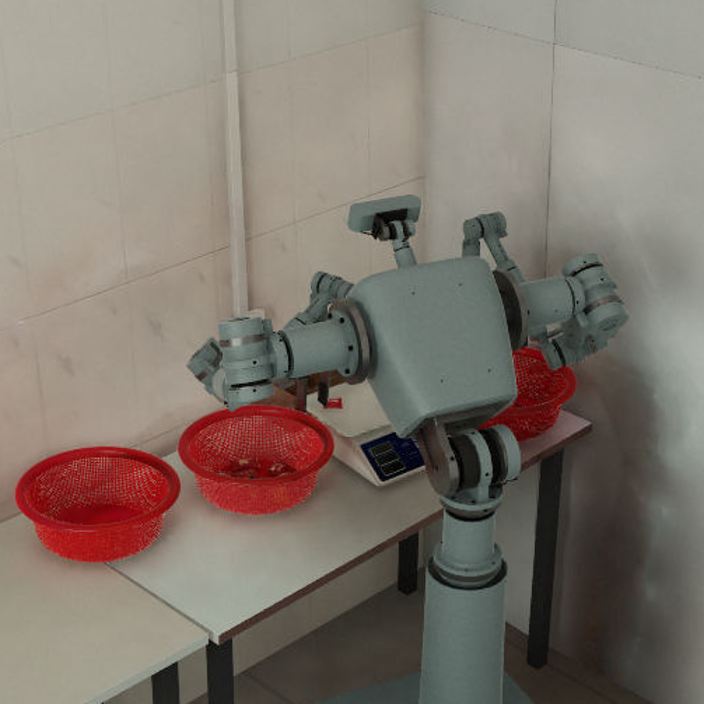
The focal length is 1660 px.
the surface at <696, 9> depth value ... 3.50 m
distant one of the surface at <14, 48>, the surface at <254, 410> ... the surface at <254, 410>
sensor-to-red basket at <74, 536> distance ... 3.44 m
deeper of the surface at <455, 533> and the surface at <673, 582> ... the surface at <673, 582>
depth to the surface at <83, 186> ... 3.53 m
